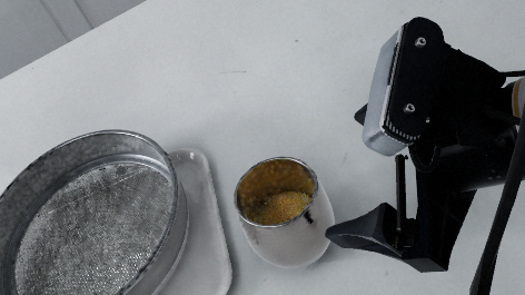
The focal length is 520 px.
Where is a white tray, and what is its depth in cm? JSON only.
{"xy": [188, 286], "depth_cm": 45.8}
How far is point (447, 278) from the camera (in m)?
0.39
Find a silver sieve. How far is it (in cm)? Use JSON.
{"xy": [18, 217], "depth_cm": 54.9}
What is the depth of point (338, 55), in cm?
59.4
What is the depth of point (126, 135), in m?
0.53
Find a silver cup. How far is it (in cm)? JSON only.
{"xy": [306, 232], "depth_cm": 38.9}
